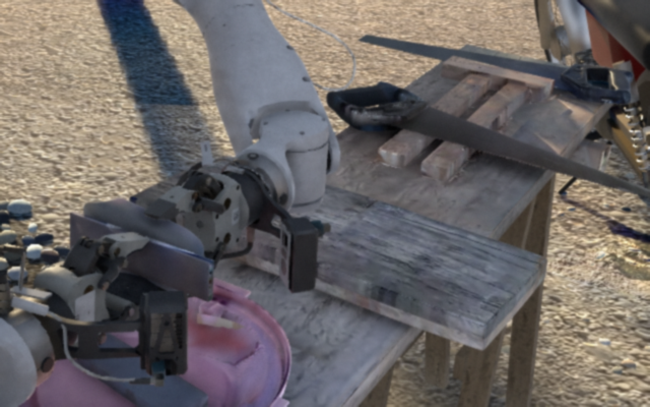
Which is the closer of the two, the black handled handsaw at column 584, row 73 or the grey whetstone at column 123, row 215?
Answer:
The grey whetstone.
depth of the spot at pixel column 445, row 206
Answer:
4.6ft.
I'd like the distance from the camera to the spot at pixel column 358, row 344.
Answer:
3.7ft.
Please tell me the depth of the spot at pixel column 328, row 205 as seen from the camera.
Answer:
4.4ft.
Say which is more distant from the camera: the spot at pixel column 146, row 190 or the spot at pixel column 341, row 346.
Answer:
The spot at pixel column 146, row 190.
